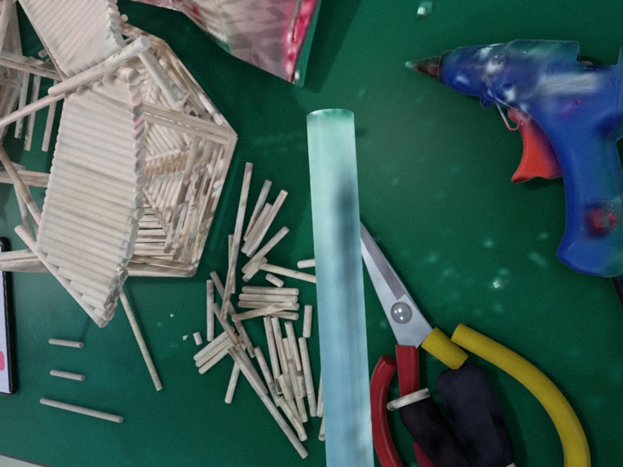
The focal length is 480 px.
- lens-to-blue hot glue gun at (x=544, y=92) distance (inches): 8.6
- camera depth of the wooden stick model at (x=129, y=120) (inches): 9.1
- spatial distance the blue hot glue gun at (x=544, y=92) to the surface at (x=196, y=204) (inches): 9.5
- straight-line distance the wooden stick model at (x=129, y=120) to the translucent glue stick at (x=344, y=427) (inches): 8.0
